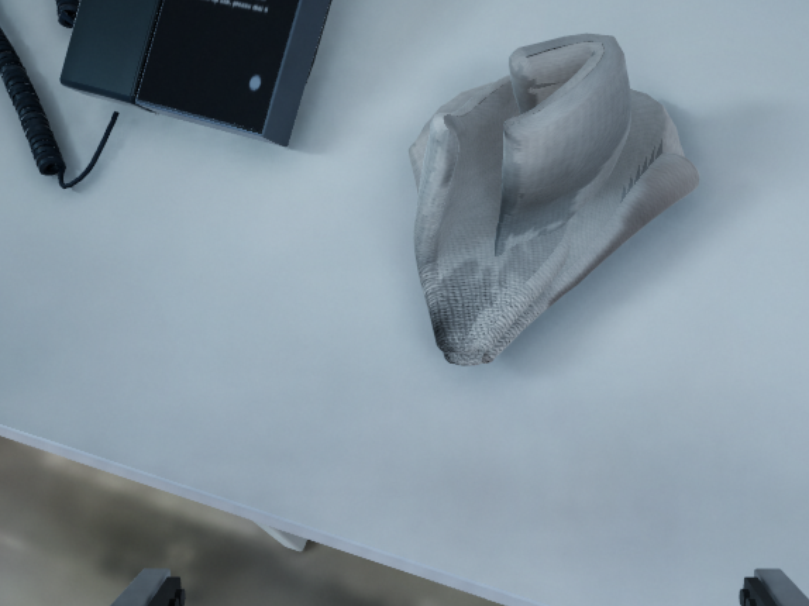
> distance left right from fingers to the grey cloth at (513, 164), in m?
0.018 metres to the right
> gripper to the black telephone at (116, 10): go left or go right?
left
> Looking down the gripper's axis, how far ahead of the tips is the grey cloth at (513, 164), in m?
0.188 metres
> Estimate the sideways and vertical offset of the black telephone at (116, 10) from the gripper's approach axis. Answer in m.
0.155 metres to the left; 0.142 metres up
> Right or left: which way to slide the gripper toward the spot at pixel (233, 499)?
left
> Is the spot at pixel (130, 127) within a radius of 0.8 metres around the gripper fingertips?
yes
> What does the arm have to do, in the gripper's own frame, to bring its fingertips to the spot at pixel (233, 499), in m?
0.086 metres to the left; 0.049 metres down; 0.204 metres forward
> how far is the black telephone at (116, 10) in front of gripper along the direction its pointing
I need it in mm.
323 millimetres
